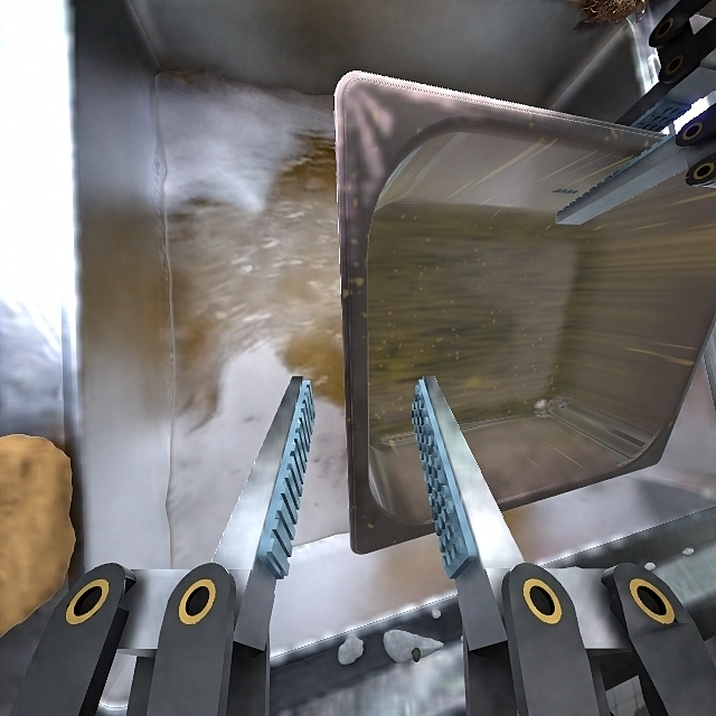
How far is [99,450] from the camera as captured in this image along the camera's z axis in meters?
0.147

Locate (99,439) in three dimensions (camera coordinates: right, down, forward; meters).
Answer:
(-0.155, 0.048, 0.148)

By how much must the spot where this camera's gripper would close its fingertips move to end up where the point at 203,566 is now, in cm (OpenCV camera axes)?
(-3.3, 2.4, -6.0)

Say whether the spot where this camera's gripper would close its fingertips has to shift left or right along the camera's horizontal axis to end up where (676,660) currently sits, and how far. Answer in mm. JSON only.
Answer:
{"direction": "right", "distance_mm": 49}

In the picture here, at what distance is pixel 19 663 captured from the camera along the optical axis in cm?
12.3

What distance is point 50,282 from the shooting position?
0.140m

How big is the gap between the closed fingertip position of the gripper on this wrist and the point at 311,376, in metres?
0.164

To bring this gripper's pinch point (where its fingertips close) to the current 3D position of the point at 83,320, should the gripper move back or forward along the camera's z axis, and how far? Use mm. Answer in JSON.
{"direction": "forward", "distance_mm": 35}

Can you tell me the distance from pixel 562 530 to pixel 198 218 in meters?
0.462

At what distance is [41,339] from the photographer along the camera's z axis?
137 millimetres

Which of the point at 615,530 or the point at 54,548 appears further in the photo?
the point at 615,530

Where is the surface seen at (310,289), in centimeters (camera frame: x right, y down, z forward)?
(-5.3, -7.7, 27.8)

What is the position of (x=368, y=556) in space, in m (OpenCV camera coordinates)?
(0.009, 0.173, 0.216)

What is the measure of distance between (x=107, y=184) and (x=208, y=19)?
0.215 meters

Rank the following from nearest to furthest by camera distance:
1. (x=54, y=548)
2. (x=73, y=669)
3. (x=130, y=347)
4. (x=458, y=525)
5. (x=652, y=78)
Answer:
1. (x=73, y=669)
2. (x=458, y=525)
3. (x=54, y=548)
4. (x=130, y=347)
5. (x=652, y=78)

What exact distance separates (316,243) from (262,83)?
0.677 ft

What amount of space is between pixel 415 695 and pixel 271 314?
306 mm

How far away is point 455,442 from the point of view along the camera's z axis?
7.8 cm

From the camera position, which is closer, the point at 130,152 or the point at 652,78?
the point at 130,152

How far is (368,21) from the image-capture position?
0.831 ft

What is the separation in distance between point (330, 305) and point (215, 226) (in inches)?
5.73

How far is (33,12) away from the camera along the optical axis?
0.151m

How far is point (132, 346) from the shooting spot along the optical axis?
186mm

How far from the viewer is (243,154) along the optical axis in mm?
276

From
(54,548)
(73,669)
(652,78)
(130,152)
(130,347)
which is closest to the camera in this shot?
(73,669)

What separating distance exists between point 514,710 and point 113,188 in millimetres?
320

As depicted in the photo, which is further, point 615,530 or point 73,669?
point 615,530
